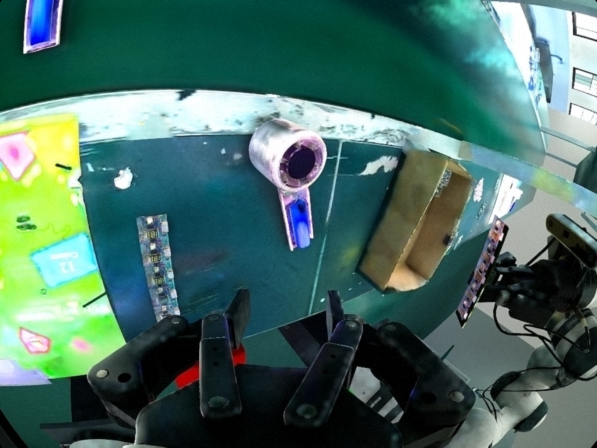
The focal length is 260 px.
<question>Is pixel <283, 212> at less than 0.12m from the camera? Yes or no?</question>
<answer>No</answer>
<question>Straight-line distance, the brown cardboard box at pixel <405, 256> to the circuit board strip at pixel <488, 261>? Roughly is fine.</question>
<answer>The direct distance between the brown cardboard box at pixel <405, 256> and the circuit board strip at pixel <488, 261> works out to 0.31m.</answer>
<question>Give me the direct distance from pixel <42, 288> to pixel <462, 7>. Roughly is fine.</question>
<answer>The direct distance between pixel <42, 288> and pixel <462, 7> works out to 0.83m.</answer>
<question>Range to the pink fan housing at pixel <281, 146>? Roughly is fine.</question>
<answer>From the lens, the pink fan housing at pixel <281, 146> is about 0.20m away.</answer>
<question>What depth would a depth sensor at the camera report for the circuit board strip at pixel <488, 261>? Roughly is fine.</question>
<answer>The distance from the camera to the circuit board strip at pixel <488, 261> comes out to 0.23m.</answer>
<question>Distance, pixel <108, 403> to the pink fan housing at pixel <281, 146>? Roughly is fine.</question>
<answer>The segment joining pixel <108, 403> and the pink fan housing at pixel <281, 146> has a length of 0.20m.</answer>
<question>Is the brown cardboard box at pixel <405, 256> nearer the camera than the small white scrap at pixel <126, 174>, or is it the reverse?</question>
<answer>When the brown cardboard box at pixel <405, 256> and the small white scrap at pixel <126, 174> are compared by distance to the camera, the closer is the small white scrap.</answer>
